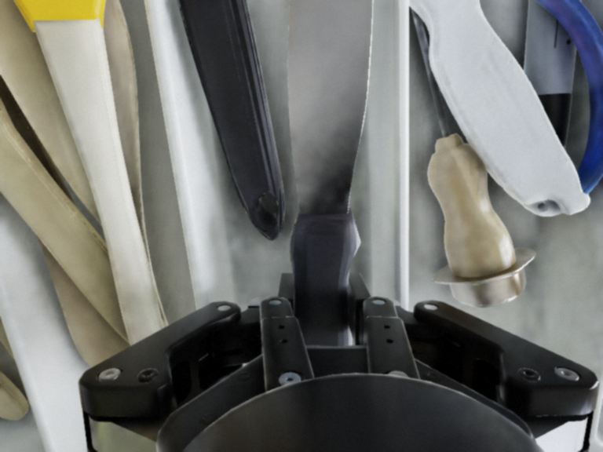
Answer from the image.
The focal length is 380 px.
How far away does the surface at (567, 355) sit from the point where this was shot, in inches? About 8.0 inches from the camera.
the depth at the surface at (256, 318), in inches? Somewhere near 5.6 inches.
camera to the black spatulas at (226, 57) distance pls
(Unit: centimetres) Maybe 14.9 centimetres.
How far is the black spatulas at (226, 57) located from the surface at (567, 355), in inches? approx 8.9 inches
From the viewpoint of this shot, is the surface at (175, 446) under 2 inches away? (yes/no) no
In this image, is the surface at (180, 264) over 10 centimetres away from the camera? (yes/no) yes
